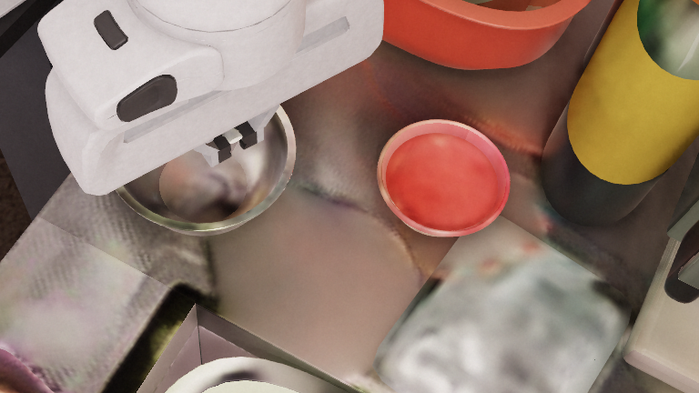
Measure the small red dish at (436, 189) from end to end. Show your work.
True span ≈ 9.7 cm
Opposite edges: (376, 177), (509, 177)
Span in the image = 509 - 376 = 133 px
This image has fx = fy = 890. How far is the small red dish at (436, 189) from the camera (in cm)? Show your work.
Distance from the camera = focal length × true span / span in the image = 890 × 9.7 / 133 = 64.9 cm
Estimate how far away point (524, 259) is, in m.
0.633
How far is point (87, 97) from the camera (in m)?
0.414
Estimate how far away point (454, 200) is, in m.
0.632
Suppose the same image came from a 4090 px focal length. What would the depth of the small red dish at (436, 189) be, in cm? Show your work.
Distance from the camera = focal length × true span / span in the image = 4090 × 9.7 / 133 = 298.3 cm
